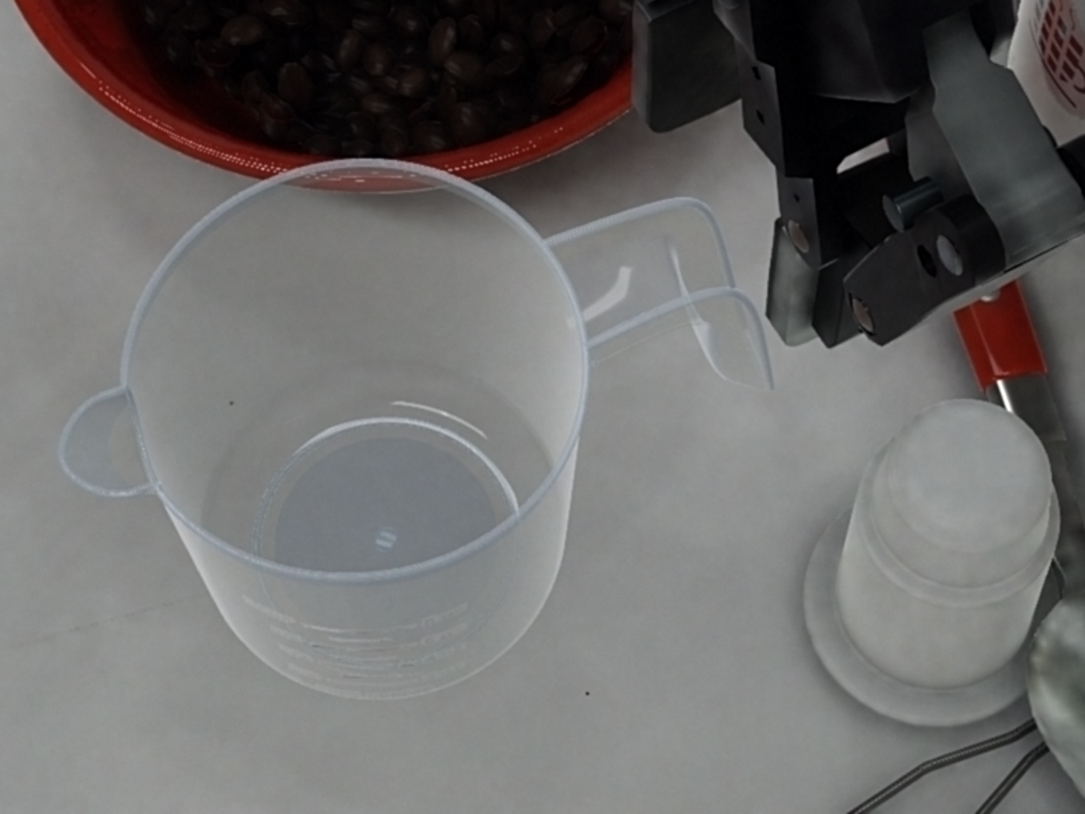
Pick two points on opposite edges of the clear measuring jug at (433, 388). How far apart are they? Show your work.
Real size ≈ 8.5 cm
Edge pixels: (240, 192), (567, 525)
Apparent size = √((567 − 240)² + (525 − 192)²) = 467 px
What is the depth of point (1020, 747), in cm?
56.5
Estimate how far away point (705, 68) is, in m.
0.489
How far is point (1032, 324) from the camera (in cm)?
60.9
